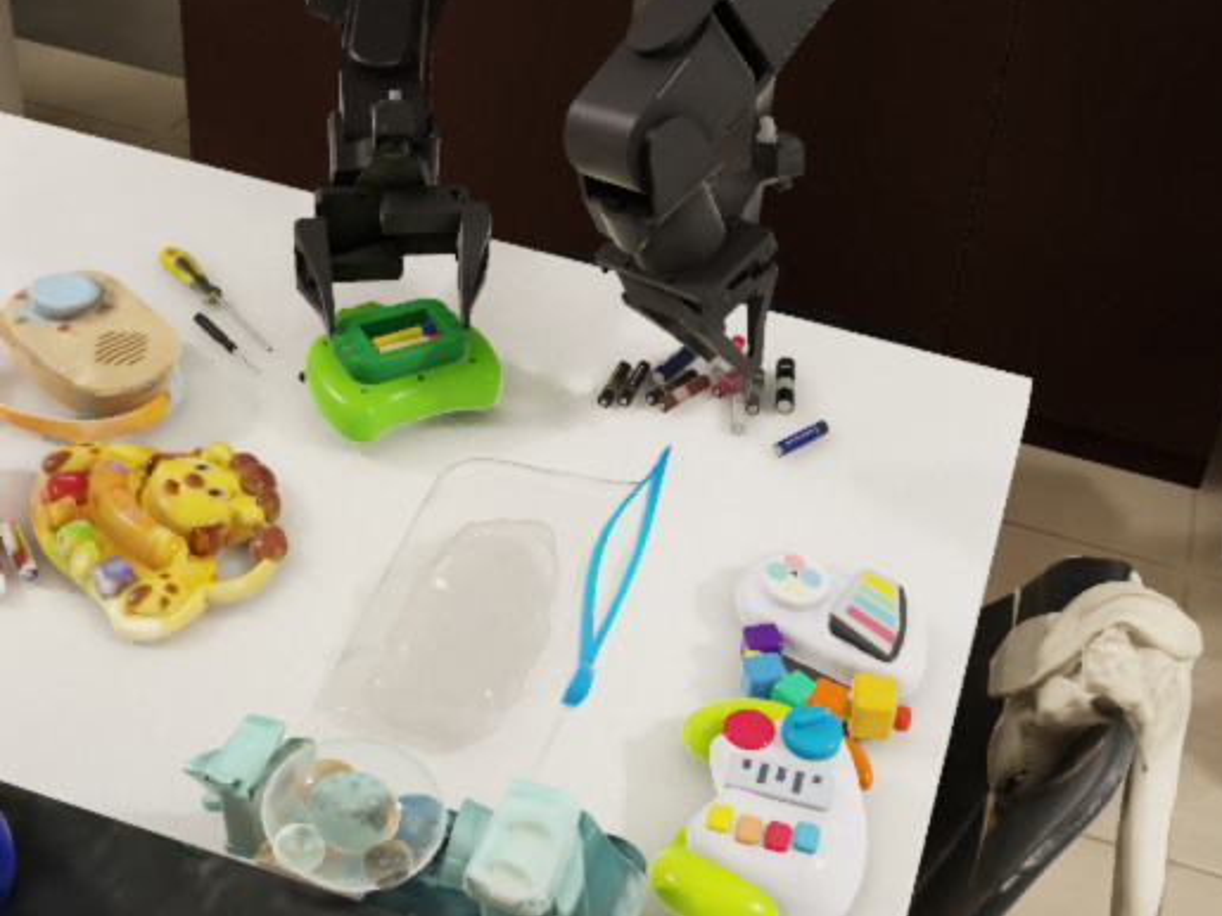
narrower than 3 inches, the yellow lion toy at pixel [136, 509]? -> No.
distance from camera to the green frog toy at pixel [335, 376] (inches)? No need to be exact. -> 42 inches.
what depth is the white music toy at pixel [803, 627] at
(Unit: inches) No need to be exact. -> 37 inches.
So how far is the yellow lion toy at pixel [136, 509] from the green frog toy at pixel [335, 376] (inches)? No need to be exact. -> 6 inches.
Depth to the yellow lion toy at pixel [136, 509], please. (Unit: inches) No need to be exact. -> 38 inches.
